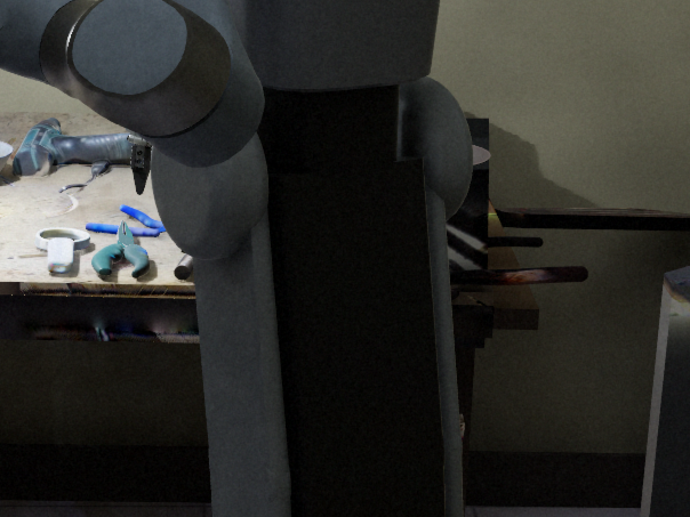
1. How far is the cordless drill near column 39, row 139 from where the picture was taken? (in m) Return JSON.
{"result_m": 2.59}
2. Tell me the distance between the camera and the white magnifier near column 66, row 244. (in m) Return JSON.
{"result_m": 2.23}
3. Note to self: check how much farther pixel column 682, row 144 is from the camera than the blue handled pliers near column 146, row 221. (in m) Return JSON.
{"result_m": 0.62}
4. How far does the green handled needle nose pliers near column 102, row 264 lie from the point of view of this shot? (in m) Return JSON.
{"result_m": 2.18}
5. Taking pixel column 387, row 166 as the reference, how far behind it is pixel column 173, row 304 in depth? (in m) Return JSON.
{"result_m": 0.42}
